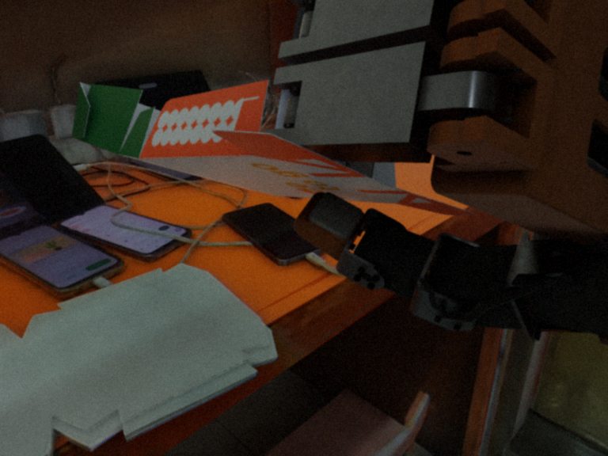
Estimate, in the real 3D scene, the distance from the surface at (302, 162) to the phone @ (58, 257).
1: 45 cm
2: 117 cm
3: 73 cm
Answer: 1
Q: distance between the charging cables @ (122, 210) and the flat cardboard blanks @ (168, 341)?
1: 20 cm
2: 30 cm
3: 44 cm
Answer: 2
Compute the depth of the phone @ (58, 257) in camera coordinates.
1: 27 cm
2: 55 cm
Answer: 2
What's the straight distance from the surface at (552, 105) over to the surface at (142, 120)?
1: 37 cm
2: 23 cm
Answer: 2
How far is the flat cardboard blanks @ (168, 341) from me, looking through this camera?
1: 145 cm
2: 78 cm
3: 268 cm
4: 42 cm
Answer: 4
